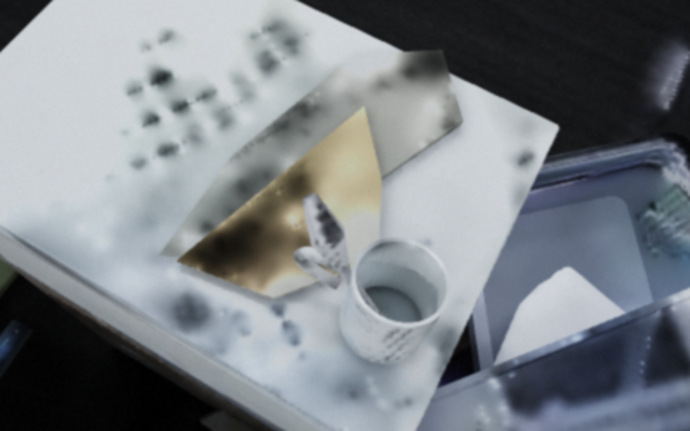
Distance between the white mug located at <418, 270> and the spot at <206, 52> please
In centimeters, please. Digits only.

30.2

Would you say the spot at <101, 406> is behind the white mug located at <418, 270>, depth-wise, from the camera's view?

Yes.

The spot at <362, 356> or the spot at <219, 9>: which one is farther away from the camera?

spot at <219, 9>

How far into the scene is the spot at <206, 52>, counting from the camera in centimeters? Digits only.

60.8

